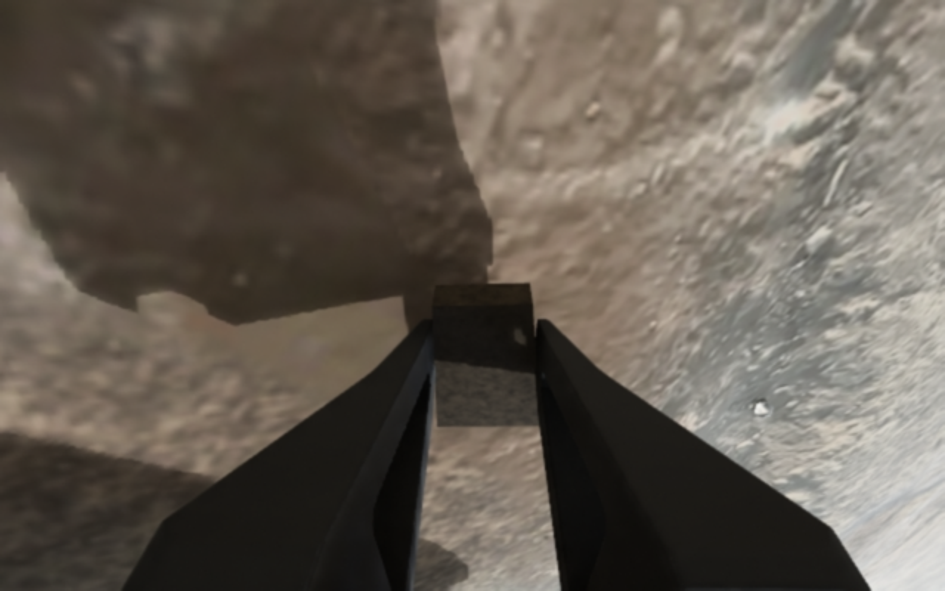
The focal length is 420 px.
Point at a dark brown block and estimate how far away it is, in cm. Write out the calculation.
Pixel: (483, 355)
Edge pixels: (434, 357), (535, 353)
Apparent size = sqrt((535 - 434)**2 + (357 - 353)**2) = 101 px
Physical size ~ 2.7 cm
Distance = focal length * physical size / apparent size = 420 * 2.7 / 101 = 11.2 cm
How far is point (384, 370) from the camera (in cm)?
8.2
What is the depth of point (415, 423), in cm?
10.2
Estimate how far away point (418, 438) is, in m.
0.10
